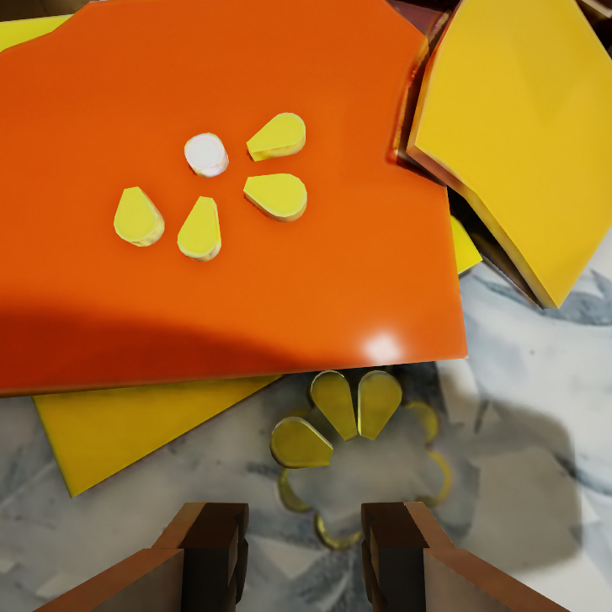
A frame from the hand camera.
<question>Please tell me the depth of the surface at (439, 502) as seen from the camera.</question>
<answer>85 millimetres.</answer>
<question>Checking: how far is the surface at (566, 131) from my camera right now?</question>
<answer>84 millimetres.</answer>
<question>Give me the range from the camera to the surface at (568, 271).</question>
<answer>87 millimetres.</answer>
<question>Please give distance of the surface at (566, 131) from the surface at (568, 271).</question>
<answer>44 millimetres.</answer>
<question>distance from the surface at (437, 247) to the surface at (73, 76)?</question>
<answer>129 millimetres.</answer>
